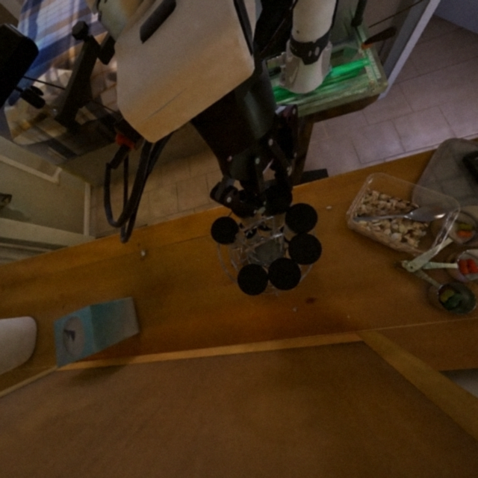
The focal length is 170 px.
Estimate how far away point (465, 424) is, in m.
0.171
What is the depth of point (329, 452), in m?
0.170
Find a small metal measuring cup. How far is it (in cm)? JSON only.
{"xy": [470, 305], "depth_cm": 34.9}
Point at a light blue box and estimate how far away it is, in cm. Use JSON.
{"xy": [84, 323], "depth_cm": 41.2}
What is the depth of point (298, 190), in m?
0.495
